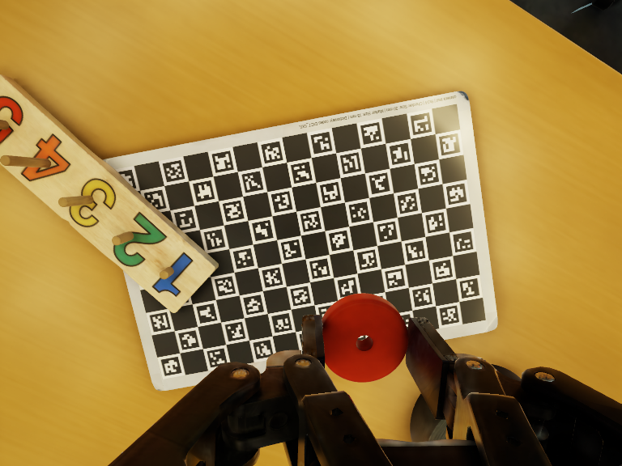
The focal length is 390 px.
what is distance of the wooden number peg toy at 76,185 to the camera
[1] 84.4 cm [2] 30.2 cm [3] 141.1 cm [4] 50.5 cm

[2] 30.2 cm

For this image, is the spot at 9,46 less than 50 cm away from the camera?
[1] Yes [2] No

[1] Yes

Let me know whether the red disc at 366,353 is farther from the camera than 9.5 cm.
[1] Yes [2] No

[1] Yes

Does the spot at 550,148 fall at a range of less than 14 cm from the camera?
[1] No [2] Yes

[1] No

